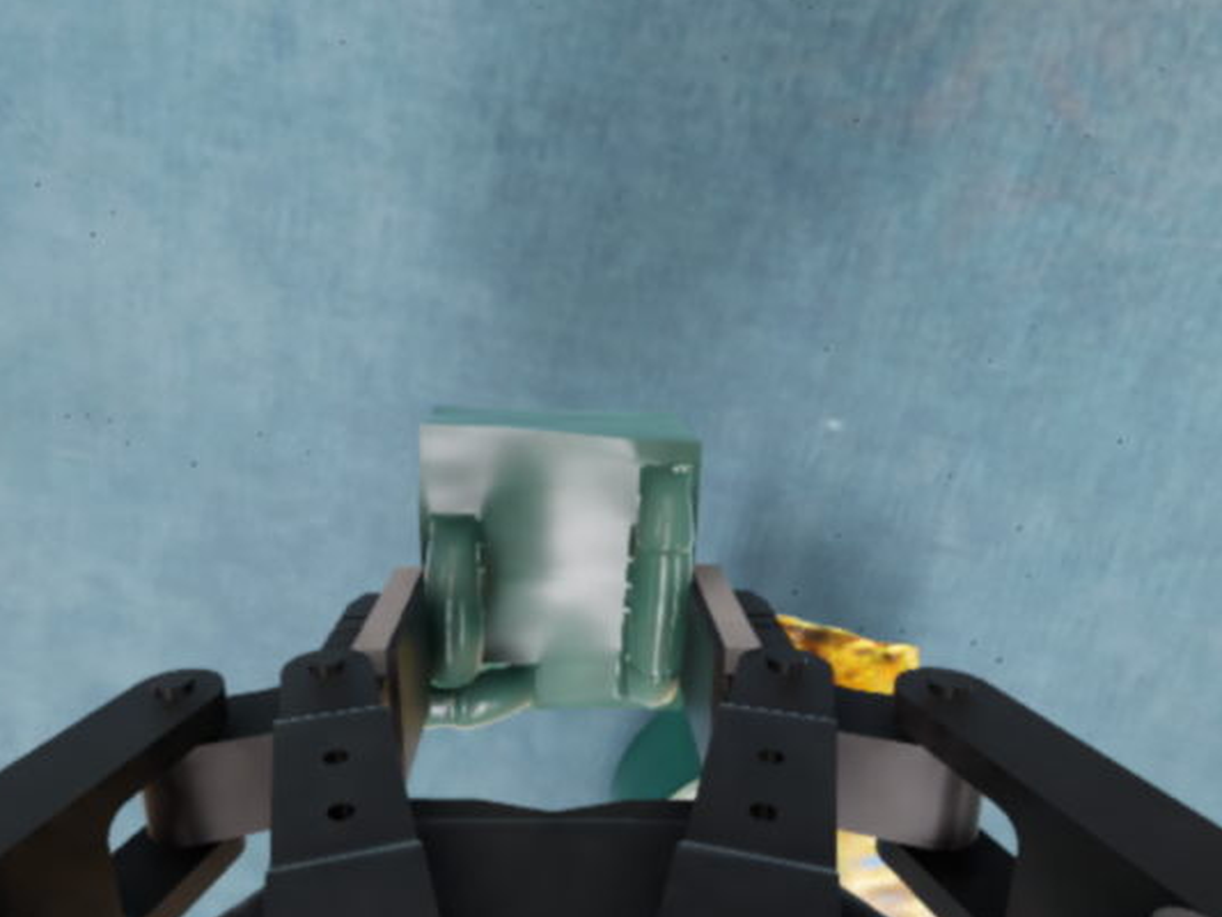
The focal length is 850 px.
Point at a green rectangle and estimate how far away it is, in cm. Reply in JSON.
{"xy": [510, 615], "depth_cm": 15.6}
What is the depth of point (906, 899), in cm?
20.1
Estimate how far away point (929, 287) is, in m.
0.248
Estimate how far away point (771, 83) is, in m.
0.233
